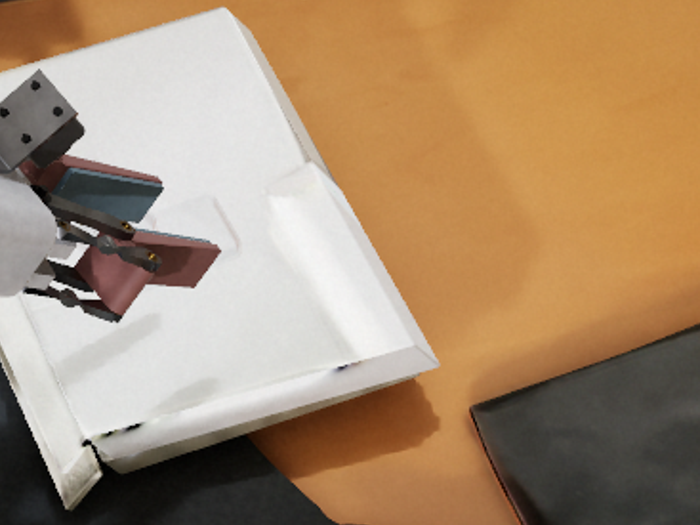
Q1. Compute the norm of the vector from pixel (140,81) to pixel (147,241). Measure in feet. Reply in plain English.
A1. Going straight from pixel (140,81) to pixel (147,241) covers 0.7 feet.

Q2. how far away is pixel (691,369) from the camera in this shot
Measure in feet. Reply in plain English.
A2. From where the picture was taken, pixel (691,369) is about 6.0 feet away.

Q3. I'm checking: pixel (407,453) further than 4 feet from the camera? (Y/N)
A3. Y.

